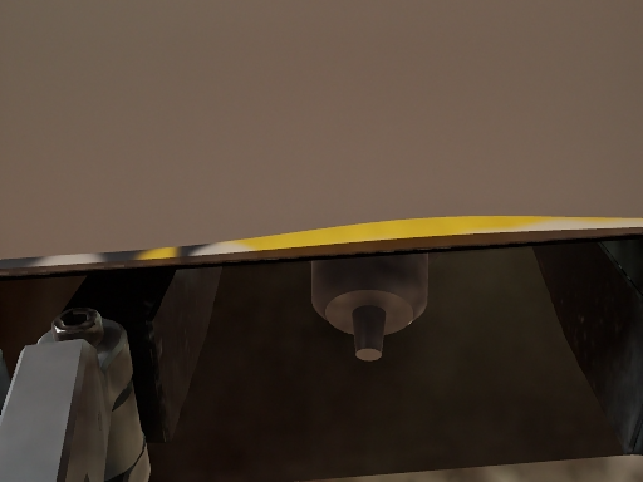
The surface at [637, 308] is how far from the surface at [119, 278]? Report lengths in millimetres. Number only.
69
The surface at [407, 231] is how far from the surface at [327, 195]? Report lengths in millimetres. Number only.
10
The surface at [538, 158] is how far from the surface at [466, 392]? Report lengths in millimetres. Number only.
92
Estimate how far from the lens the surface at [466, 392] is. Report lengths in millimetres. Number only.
154
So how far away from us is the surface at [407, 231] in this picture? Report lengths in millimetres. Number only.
72
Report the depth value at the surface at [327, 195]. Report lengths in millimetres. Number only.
74
